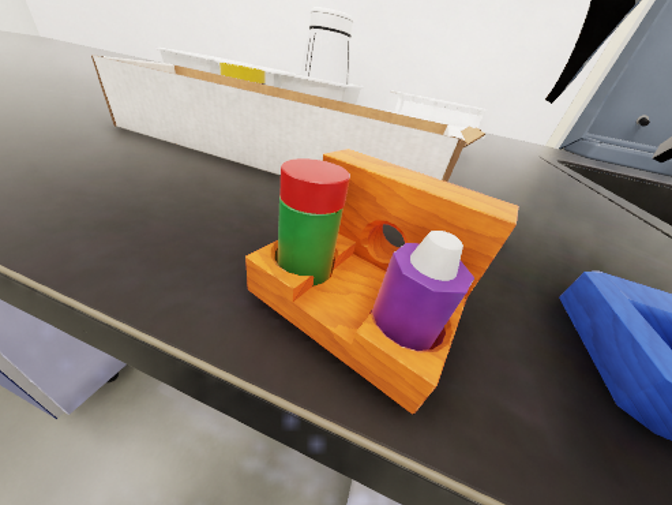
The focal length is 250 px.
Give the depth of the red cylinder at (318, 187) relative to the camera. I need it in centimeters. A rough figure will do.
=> 6 centimeters
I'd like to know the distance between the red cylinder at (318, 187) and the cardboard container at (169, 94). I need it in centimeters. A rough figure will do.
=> 19 centimeters
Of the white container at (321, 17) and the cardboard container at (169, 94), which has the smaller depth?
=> The cardboard container
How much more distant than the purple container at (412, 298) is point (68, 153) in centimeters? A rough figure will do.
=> 10 centimeters
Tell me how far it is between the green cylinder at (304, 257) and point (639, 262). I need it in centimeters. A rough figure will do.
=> 22 centimeters
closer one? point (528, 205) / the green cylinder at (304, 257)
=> The green cylinder at (304, 257)
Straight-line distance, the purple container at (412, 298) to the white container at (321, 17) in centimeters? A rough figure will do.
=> 68 centimeters
